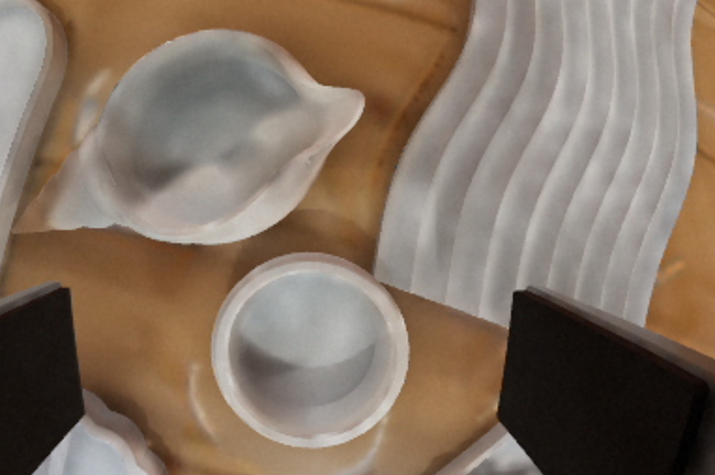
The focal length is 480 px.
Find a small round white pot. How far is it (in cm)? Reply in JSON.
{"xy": [285, 382], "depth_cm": 15.5}
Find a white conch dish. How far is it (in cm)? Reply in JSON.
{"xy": [216, 163], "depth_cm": 15.5}
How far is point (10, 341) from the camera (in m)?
0.07
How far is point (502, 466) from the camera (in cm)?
15.6
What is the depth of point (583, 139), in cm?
15.3
